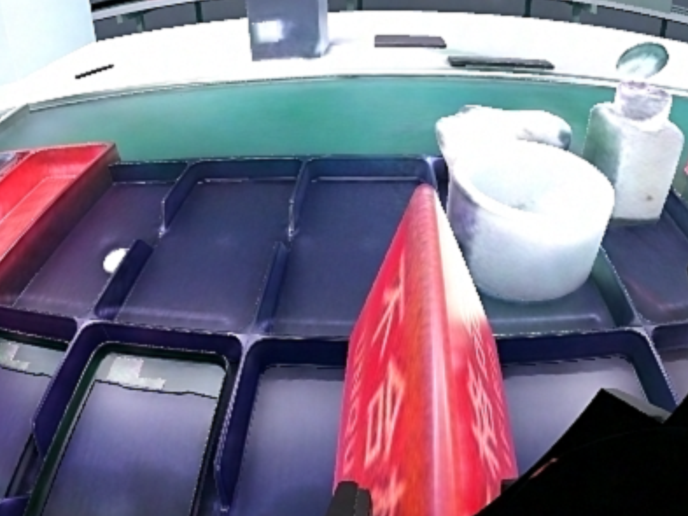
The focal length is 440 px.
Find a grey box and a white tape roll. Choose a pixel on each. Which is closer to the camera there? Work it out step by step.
Grey box: pixel (280, 28), depth: about 60.4 cm
White tape roll: pixel (531, 233), depth: about 20.1 cm
Compare the depths: 20.1 < 60.4
Answer: white tape roll
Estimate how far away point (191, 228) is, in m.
0.281
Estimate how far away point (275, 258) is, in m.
0.232
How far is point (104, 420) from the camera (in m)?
0.158
